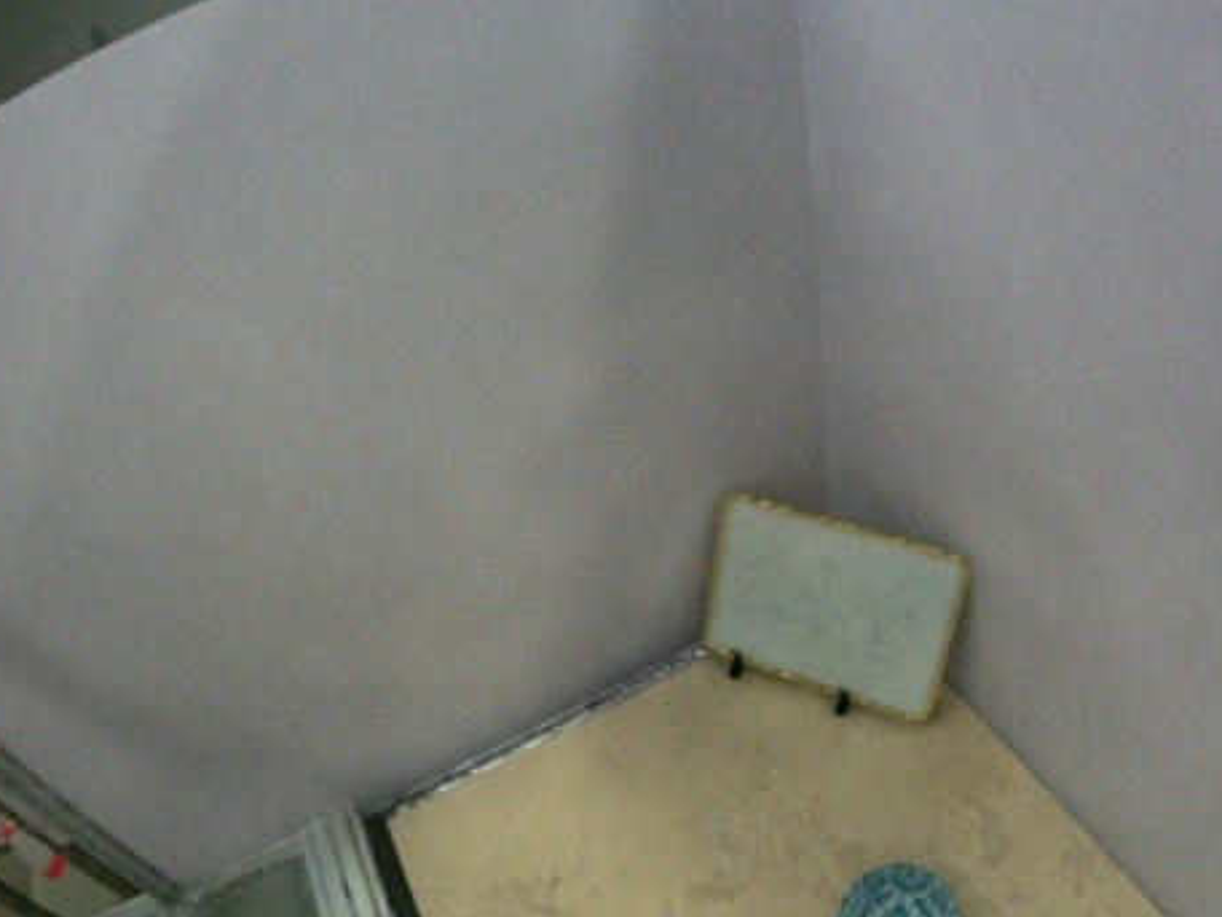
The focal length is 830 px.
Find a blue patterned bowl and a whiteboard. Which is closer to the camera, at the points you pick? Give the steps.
Blue patterned bowl: at (904, 915), depth ≈ 77.4 cm
Whiteboard: at (840, 631), depth ≈ 97.0 cm
Compare the depths: 77.4 < 97.0
Answer: blue patterned bowl
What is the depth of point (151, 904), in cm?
88.6
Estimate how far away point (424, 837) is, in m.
0.94
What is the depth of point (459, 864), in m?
0.91
